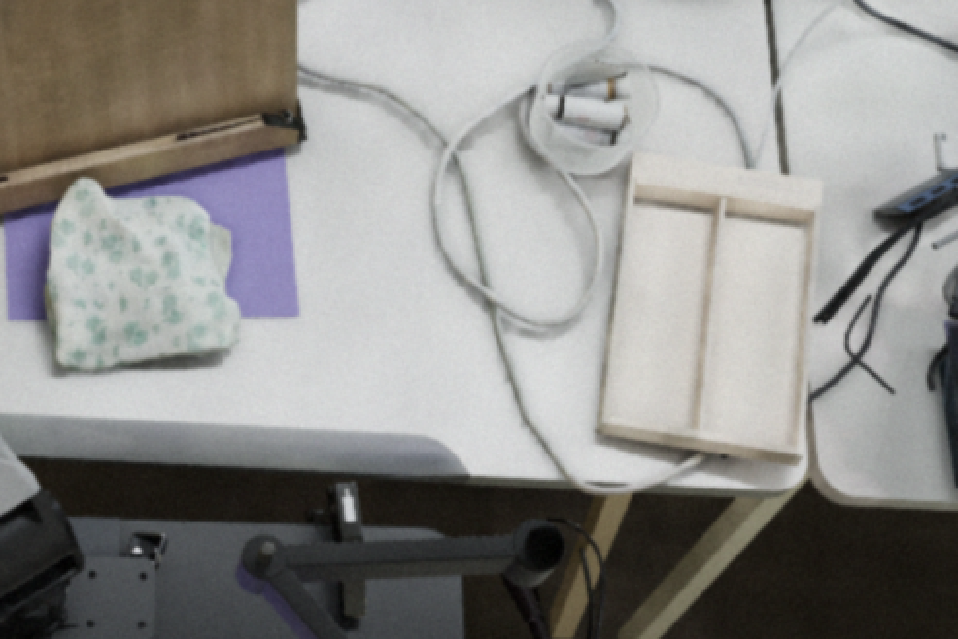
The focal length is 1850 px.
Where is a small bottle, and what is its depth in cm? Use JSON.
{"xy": [587, 109], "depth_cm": 171.6}
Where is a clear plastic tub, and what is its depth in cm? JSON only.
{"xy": [560, 67], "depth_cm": 175.9}
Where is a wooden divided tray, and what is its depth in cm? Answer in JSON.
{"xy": [721, 387], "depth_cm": 168.7}
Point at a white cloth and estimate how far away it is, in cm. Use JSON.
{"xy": [94, 290], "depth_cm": 160.3}
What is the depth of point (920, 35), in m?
1.877
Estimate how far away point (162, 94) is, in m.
1.635
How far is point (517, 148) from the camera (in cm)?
176.7
